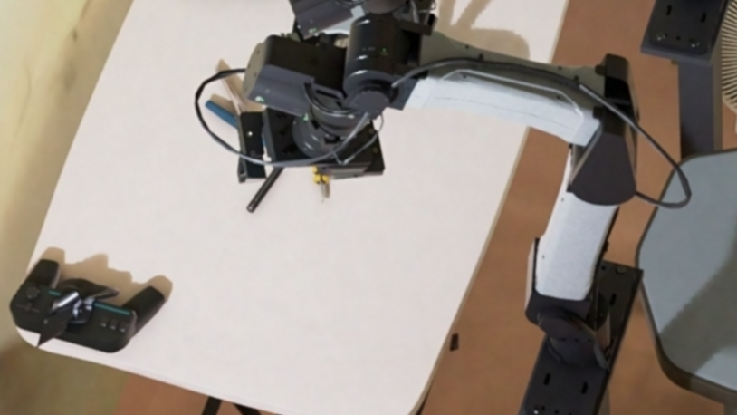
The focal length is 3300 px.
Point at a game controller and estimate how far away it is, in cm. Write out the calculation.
Location: (81, 294)
Edge pixels: (13, 295), (142, 329)
Size in pixels = √((142 - 13)² + (329 - 295)²) = 133 px
Real size ≈ 14.3 cm
Distance from the camera = focal length × real size / size in pixels = 3300 × 14.3 / 133 = 354.8 cm
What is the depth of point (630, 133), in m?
3.109
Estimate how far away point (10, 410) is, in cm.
381.6
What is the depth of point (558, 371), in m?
3.441
